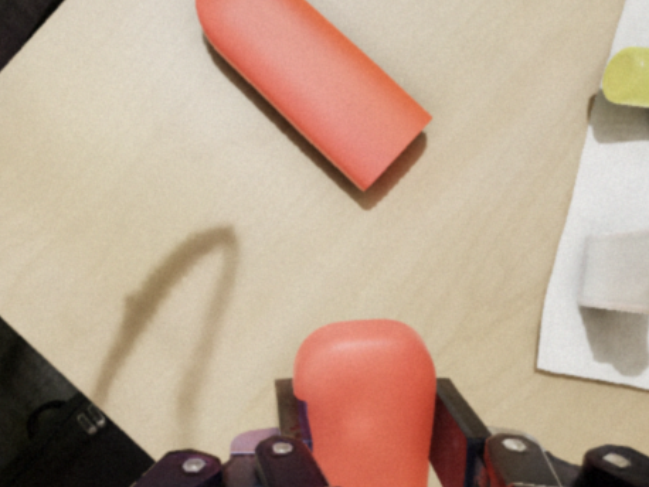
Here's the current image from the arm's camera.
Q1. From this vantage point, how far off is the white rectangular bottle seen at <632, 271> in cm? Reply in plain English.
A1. The depth of the white rectangular bottle seen at <632, 271> is 21.4 cm.

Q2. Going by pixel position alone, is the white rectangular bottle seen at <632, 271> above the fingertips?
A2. Yes.

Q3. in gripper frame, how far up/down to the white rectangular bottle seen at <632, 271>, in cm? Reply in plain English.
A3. In gripper coordinates, the vertical correction needed to align with the white rectangular bottle seen at <632, 271> is 3.0 cm up.

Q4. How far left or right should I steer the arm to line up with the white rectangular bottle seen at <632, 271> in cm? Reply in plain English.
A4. In the left-right direction, the white rectangular bottle seen at <632, 271> is displaced from the claw by 10.9 cm right.

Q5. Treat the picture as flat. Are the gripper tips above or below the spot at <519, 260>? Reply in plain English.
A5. In the picture, the gripper tips are below the spot at <519, 260>.

